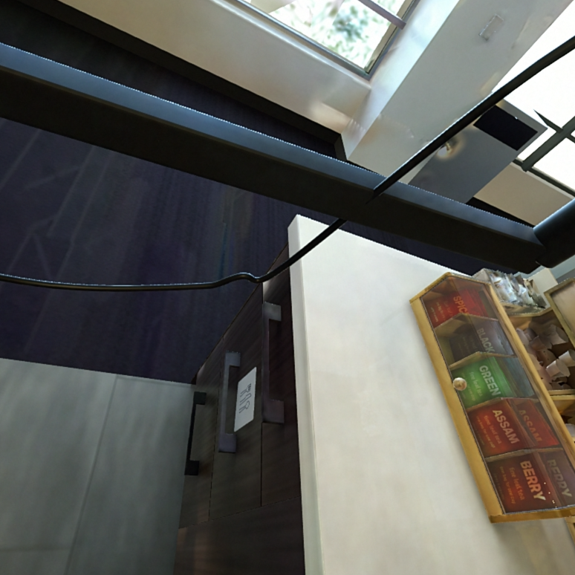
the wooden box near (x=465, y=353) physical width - 15.1 centimeters
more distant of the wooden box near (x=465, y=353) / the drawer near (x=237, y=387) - the drawer
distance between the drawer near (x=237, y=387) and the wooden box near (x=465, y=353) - 47.1 centimeters
